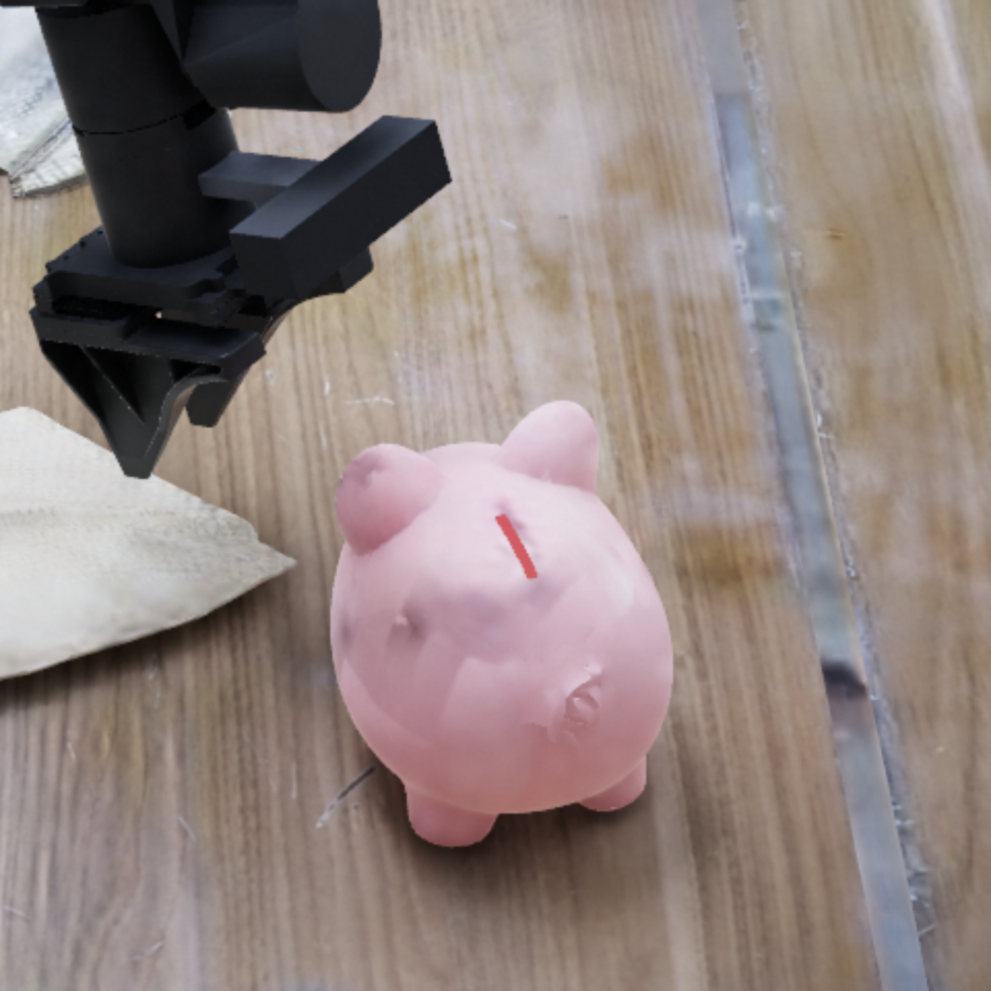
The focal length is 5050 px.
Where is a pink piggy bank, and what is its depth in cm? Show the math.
Position in the image: (459, 638)
Edge pixels: (452, 444), (541, 811)
Apparent size = √((541 - 452)² + (811 - 444)²) = 378 px
True size ≈ 13.9 cm
Depth = focal length × true size / apparent size = 5050 × 13.9 / 378 = 185.7 cm
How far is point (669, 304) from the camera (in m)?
2.08
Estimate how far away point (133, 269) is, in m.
1.86
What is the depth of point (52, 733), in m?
1.89
